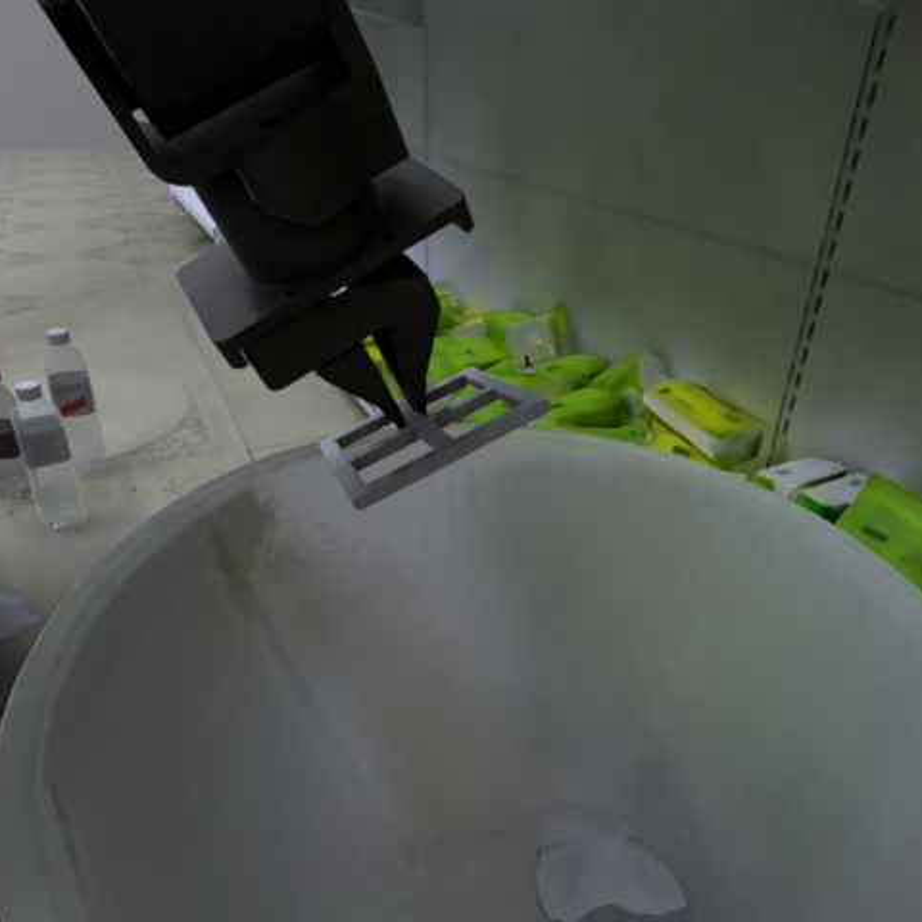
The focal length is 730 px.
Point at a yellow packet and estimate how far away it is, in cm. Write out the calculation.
Location: (709, 431)
Opposite edges: (646, 390), (756, 458)
Apparent span = √((756 - 646)² + (458 - 390)²) = 129 px
Physical span ≈ 13.2 cm
Distance = focal length × physical span / apparent span = 730 × 13.2 / 129 = 74.7 cm
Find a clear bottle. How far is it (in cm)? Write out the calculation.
Location: (39, 415)
Opposite edges: (31, 401), (67, 526)
Apparent span = √((67 - 31)² + (526 - 401)²) = 130 px
Physical span ≈ 17.3 cm
Distance = focal length × physical span / apparent span = 730 × 17.3 / 130 = 97.1 cm
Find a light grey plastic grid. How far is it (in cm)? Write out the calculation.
Location: (423, 431)
Opposite edges: (337, 478), (514, 385)
Apparent span = √((514 - 337)² + (478 - 385)²) = 200 px
Physical span ≈ 8.4 cm
Distance = focal length × physical span / apparent span = 730 × 8.4 / 200 = 30.7 cm
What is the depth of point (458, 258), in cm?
131.9
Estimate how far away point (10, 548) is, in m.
0.929
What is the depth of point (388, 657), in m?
0.506
